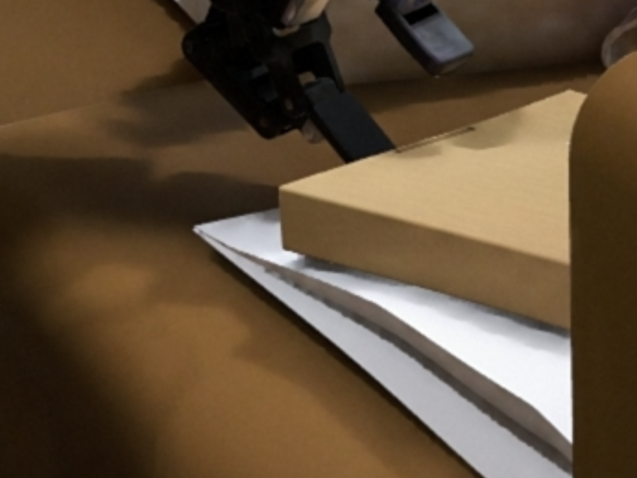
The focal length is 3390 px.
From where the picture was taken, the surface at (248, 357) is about 1.28 m away.
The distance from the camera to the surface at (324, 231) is 1.26 m.
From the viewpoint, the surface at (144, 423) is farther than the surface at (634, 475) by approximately 0.35 m.
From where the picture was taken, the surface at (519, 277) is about 1.19 m away.
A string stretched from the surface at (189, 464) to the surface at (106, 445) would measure 0.07 m.
